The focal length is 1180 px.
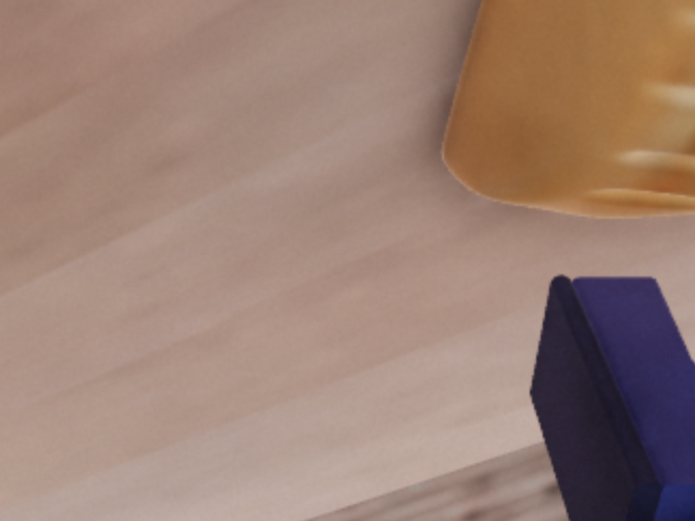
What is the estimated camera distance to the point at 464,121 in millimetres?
213

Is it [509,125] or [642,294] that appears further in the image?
[509,125]

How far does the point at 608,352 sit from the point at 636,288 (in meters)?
0.01

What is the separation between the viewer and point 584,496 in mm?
129

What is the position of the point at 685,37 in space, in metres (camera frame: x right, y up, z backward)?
(0.048, 0.032, -0.173)

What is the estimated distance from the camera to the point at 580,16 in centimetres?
18.0

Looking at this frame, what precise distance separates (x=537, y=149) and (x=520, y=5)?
0.02m

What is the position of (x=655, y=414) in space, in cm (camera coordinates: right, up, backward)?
(3.0, -1.5, -12.1)

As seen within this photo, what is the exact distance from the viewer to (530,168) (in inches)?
7.94

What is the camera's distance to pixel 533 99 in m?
0.20

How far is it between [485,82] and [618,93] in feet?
0.09

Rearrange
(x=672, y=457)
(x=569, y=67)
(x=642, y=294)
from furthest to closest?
(x=569, y=67) → (x=642, y=294) → (x=672, y=457)

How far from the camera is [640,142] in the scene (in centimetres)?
18.9

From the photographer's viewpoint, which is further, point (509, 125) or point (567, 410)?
point (509, 125)

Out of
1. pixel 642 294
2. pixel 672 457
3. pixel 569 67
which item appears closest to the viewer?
pixel 672 457

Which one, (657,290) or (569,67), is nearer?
(657,290)

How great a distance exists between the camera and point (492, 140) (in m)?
0.21

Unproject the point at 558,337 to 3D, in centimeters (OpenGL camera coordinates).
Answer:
(2.4, -0.9, -13.8)

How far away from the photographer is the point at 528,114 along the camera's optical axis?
197 mm

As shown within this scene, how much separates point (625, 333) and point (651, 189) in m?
0.08

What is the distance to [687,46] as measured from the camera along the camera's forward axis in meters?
0.17
